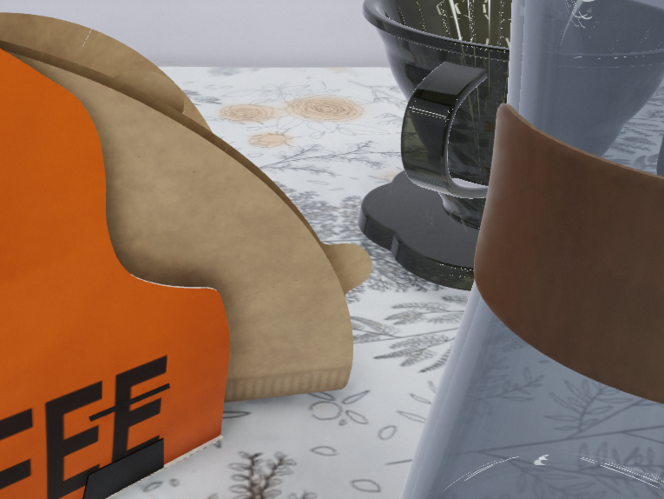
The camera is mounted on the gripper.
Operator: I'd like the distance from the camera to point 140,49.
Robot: around 19.3 in
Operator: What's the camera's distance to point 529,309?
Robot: around 5.1 in
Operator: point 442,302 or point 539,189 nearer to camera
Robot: point 539,189
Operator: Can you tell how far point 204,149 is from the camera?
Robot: around 6.6 in
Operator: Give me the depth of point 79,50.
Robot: around 7.2 in
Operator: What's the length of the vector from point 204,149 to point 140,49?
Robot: around 13.5 in
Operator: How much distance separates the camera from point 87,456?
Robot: around 7.5 in
